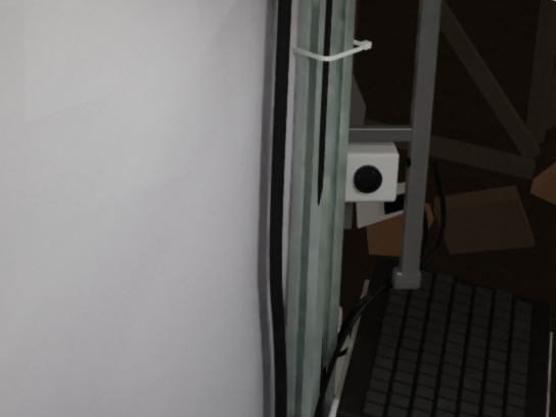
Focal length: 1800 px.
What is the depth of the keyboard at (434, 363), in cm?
152.9
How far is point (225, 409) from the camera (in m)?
1.399
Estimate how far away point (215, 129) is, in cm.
128.3
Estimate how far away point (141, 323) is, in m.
1.288
